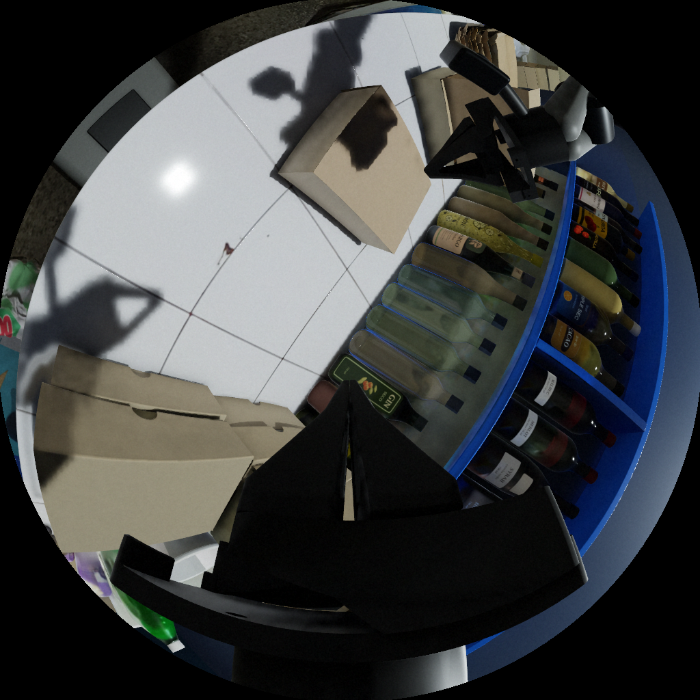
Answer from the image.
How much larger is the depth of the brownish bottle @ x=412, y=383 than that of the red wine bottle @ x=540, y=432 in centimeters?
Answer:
15.9 centimetres
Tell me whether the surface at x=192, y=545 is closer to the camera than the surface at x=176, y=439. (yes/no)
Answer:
no
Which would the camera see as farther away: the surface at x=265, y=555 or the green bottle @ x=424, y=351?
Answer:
the green bottle @ x=424, y=351
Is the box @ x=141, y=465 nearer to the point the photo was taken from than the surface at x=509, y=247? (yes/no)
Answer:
yes
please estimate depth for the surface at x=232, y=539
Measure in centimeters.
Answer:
3.1 centimetres
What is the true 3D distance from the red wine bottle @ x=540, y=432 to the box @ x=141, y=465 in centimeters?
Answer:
55.3 centimetres
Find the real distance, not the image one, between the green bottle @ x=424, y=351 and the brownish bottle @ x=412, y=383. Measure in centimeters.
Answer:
7.2 centimetres
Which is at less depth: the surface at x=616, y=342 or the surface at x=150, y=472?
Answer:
the surface at x=150, y=472
